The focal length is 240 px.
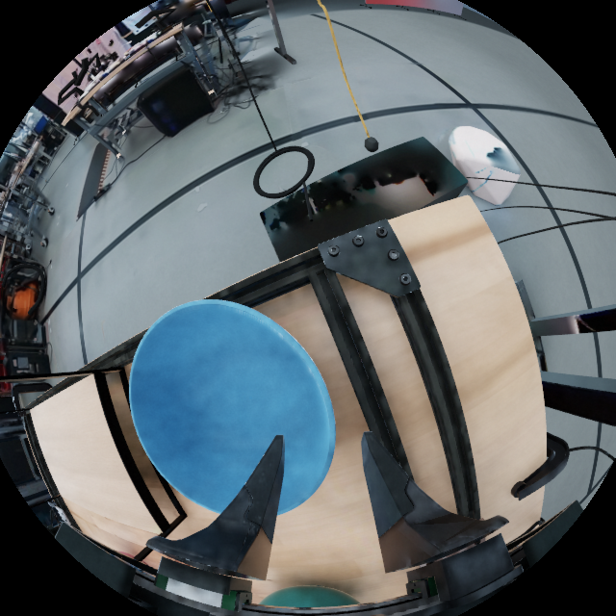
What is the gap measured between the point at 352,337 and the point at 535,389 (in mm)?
209

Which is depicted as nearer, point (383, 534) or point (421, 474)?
point (383, 534)

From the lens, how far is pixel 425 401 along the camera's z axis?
16.9cm

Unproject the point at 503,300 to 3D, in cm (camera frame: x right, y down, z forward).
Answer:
(18.3, -0.7, 16.8)

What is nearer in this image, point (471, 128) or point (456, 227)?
point (456, 227)

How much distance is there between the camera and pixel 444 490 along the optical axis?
0.497ft

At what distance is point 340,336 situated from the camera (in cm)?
16.7

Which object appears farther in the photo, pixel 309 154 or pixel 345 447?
pixel 309 154

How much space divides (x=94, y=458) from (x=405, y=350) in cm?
37.4

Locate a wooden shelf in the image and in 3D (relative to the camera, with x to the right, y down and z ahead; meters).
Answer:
[67, 424], at (-0.335, 0.163, 0.175)

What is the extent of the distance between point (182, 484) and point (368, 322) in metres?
0.194

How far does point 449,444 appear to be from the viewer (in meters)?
0.143

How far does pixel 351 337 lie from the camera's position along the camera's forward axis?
171mm

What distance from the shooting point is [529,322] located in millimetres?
798

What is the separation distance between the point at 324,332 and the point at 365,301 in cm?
4.1

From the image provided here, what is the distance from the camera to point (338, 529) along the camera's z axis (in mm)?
160

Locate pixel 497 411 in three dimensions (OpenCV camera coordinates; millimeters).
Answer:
(176, 97, 155)

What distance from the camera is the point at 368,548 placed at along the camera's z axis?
0.496 ft
